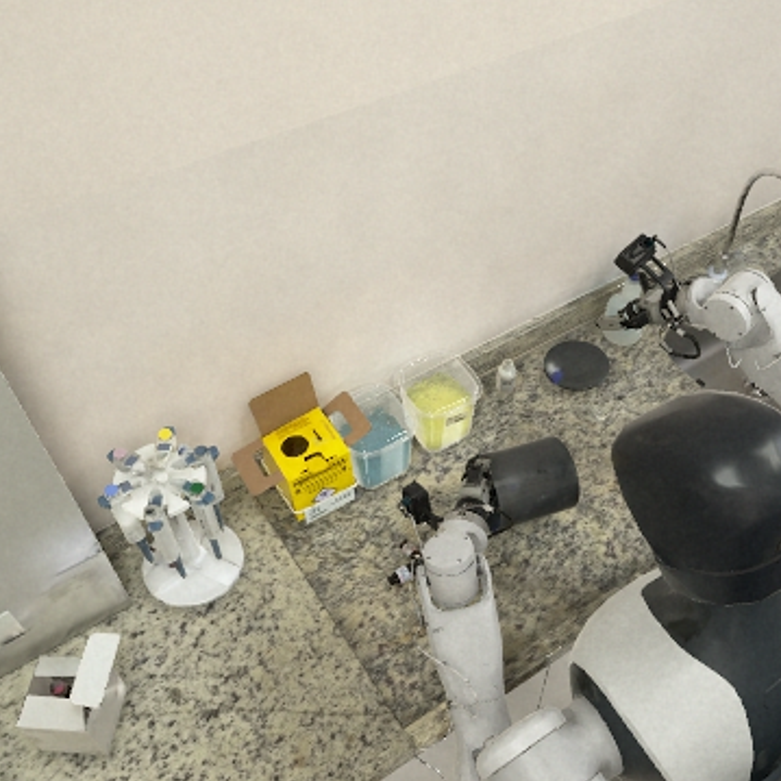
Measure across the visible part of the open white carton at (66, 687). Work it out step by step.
True span ≈ 13.4 cm
Opposite edges: (33, 678), (123, 704)
Span in pixels = √((123 - 33)² + (704 - 678)²) = 94 px
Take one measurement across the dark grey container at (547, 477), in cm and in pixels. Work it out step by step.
True span ≈ 13.2 cm
Opposite edges: (521, 444), (541, 517)
Span in pixels = √((541 - 521)² + (517 - 444)²) = 76 px
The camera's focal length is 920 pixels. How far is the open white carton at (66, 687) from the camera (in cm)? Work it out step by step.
Depth = focal length · true span / span in pixels = 920 · 13.4 / 94 = 131.1 cm
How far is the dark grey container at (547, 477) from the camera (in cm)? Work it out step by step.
Depth = focal length · true span / span in pixels = 920 · 13.2 / 76 = 159.8 cm
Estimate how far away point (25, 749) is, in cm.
137.0
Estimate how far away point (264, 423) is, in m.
1.564
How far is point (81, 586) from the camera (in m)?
1.402
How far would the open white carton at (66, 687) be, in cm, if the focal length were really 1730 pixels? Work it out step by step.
Depth = focal length · true span / span in pixels = 1730 · 13.4 / 94 = 246.6 cm
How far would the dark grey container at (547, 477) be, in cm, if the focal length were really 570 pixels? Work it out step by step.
Depth = focal length · true span / span in pixels = 570 · 13.2 / 76 = 99.0 cm
